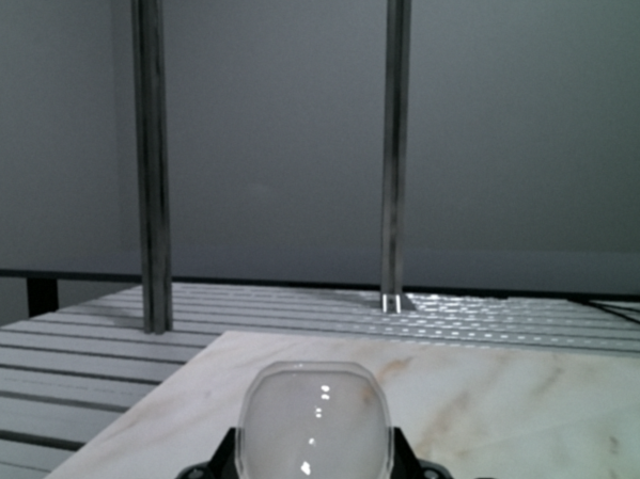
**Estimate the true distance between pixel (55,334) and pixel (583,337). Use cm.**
81.5 centimetres.

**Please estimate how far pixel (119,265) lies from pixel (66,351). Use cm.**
81.7 centimetres.

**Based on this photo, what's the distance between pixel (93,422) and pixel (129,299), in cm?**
44.6 centimetres.

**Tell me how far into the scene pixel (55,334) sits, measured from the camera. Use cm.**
45.2 centimetres.

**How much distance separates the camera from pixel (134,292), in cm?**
69.5 centimetres.

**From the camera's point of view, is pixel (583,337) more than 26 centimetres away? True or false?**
True.

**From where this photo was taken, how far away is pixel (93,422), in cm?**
25.5 centimetres.

